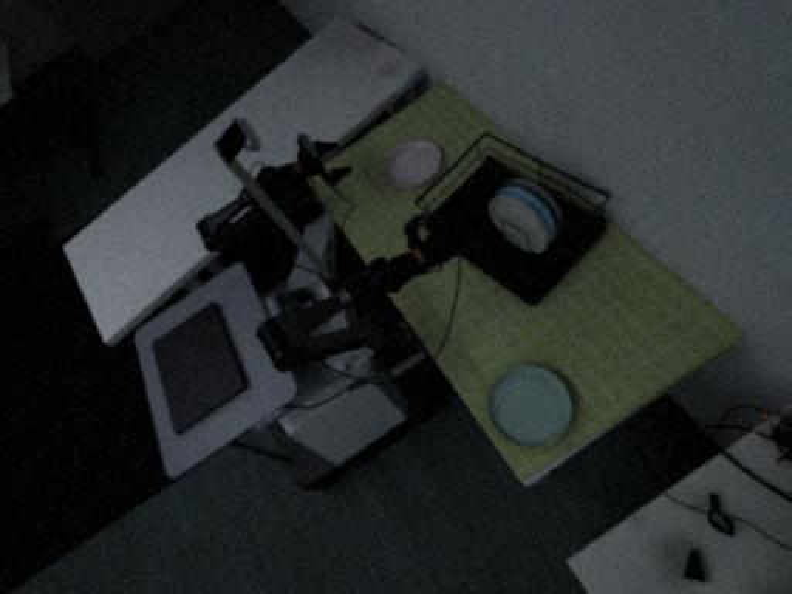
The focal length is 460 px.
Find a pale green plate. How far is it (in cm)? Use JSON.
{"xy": [539, 406], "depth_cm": 105.0}
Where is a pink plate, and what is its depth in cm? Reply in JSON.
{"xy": [413, 161], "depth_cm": 149.7}
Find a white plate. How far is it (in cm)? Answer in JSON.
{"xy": [514, 217], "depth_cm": 117.9}
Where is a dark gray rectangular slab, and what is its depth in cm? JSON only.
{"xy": [200, 351], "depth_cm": 132.6}
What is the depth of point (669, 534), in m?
0.89
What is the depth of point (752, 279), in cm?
87.9
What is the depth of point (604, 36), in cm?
82.8
